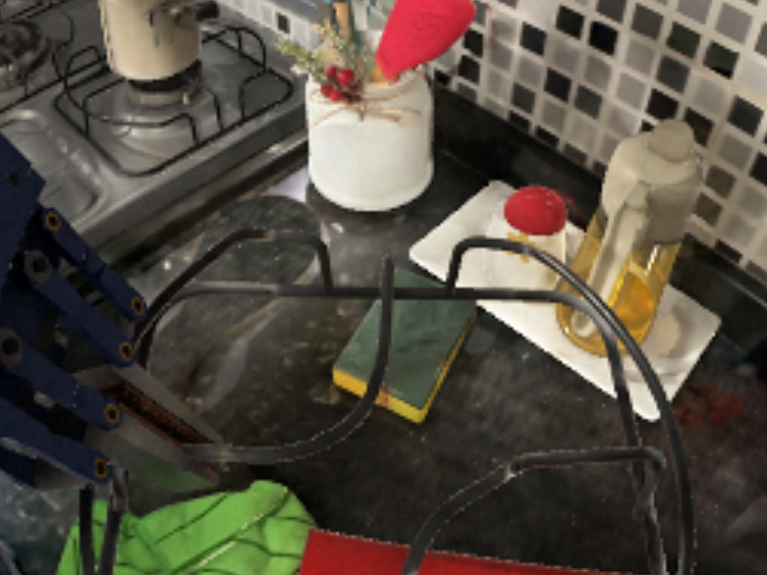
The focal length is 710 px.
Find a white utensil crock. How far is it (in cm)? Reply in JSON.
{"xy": [380, 157], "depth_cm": 60.3}
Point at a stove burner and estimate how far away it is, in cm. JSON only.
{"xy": [22, 38], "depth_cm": 81.0}
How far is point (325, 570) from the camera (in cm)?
35.9
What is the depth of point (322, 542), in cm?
36.8
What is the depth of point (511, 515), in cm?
46.7
